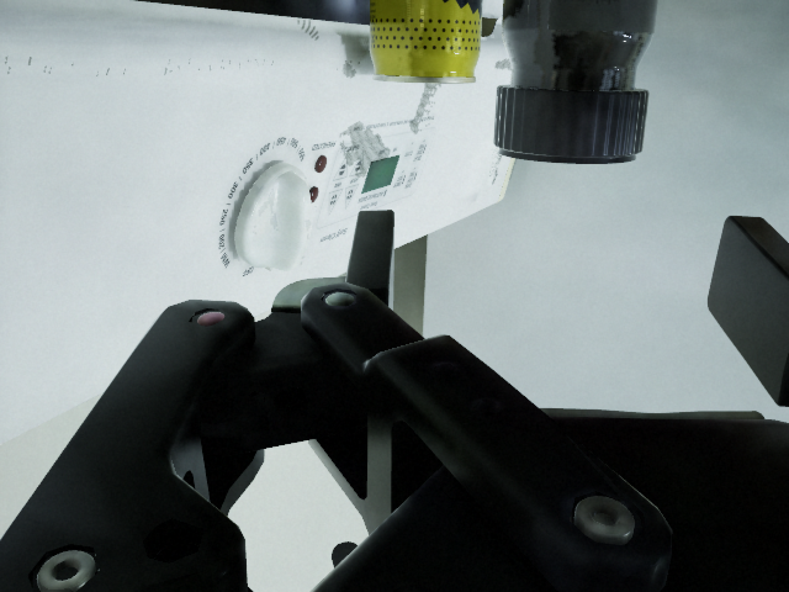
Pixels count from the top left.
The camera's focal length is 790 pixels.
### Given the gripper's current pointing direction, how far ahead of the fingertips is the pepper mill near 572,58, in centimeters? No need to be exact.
Along the gripper's pointing direction, the pepper mill near 572,58 lies ahead of the fingertips by 3 centimeters.

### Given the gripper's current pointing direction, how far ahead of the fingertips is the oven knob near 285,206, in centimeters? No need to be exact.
Along the gripper's pointing direction, the oven knob near 285,206 lies ahead of the fingertips by 19 centimeters.

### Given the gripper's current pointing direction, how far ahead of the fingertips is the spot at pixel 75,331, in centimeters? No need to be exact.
Along the gripper's pointing direction, the spot at pixel 75,331 lies ahead of the fingertips by 10 centimeters.

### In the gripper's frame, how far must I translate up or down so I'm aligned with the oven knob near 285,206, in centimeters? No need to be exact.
For the arm to point straight at the oven knob near 285,206, its up/down shift in the tool frame is 6 centimeters down.

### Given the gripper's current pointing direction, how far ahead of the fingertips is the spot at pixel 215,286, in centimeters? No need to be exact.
Along the gripper's pointing direction, the spot at pixel 215,286 lies ahead of the fingertips by 18 centimeters.

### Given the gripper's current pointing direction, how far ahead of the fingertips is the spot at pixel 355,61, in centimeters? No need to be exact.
Along the gripper's pointing direction, the spot at pixel 355,61 lies ahead of the fingertips by 26 centimeters.

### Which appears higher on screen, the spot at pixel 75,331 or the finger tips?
The finger tips are higher in the photo.

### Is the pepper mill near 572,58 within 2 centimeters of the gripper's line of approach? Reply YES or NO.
NO

